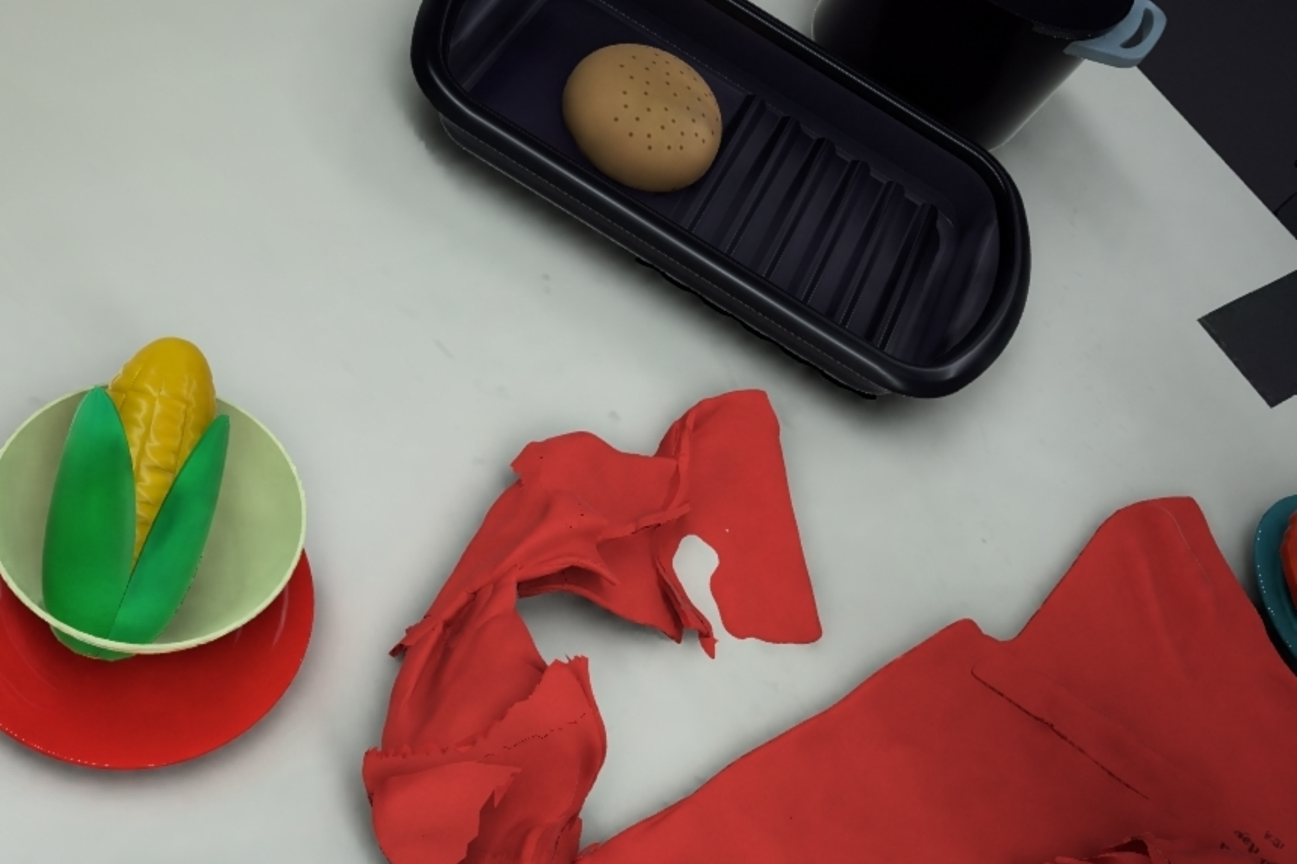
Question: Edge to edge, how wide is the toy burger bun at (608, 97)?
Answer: 6.5 cm.

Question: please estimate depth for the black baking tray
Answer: 54.0 cm.

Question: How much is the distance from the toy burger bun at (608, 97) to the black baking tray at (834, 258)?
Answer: 11.2 cm.

